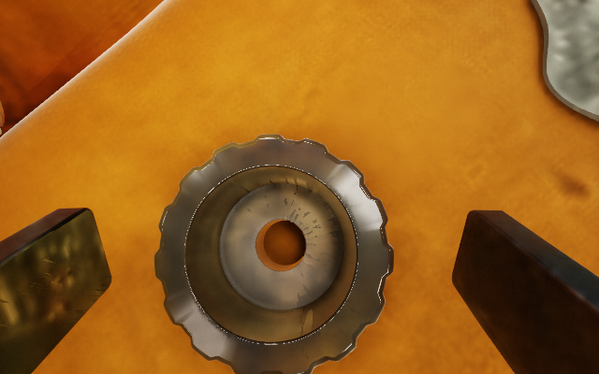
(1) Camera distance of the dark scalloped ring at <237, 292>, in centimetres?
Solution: 8.3 centimetres
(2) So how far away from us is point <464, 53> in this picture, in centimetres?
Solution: 10.2 centimetres
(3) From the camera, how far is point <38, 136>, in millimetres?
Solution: 112 millimetres
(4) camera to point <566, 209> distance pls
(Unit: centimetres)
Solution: 9.5 centimetres
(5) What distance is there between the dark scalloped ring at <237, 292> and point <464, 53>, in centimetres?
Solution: 11.4 centimetres
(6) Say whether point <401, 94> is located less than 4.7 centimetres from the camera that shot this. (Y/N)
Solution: N
